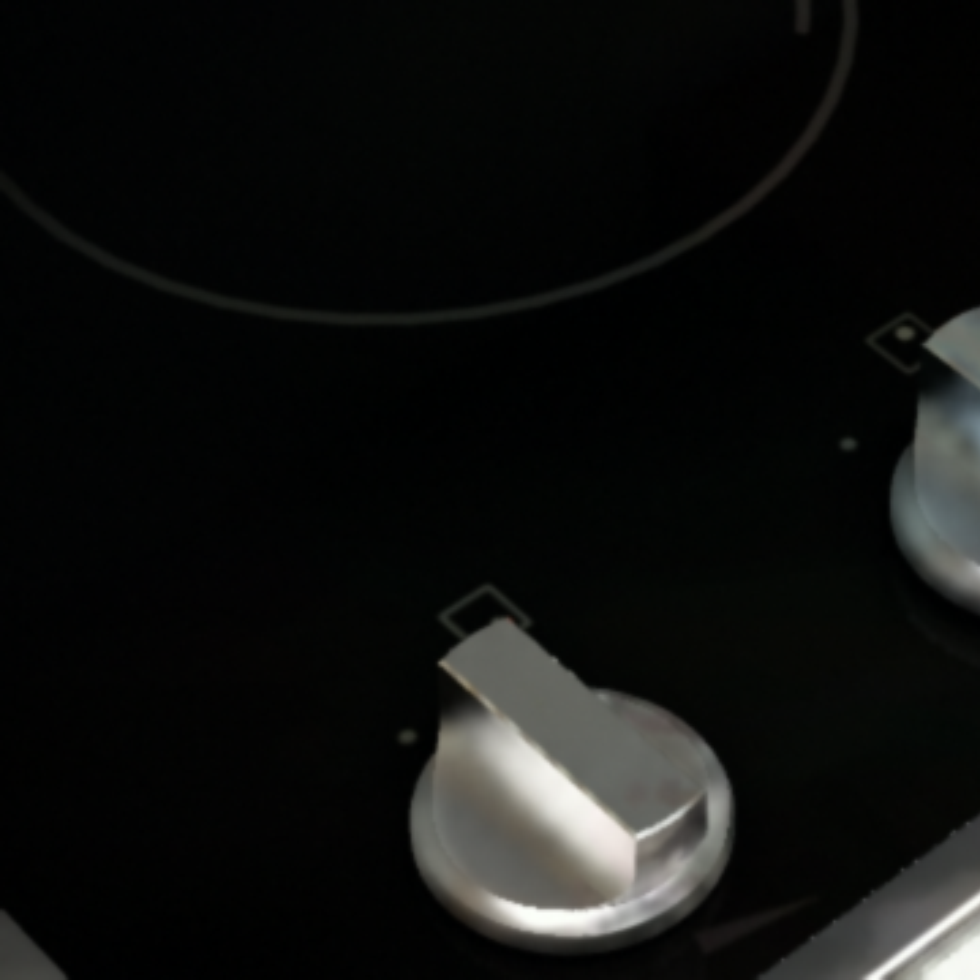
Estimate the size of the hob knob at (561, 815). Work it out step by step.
True size ≈ 3.9 cm
Opposite edges: (438, 743), (704, 898)
Size in the image = √((704 − 438)² + (898 − 743)²) = 308 px
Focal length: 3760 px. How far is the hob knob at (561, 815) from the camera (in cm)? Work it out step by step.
Distance = focal length × true size / size in the image = 3760 × 3.9 / 308 = 47.6 cm
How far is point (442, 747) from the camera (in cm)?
46.9
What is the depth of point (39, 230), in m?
0.545
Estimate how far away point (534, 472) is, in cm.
51.5
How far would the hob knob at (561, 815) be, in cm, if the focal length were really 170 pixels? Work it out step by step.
Distance = focal length × true size / size in the image = 170 × 3.9 / 308 = 2.2 cm
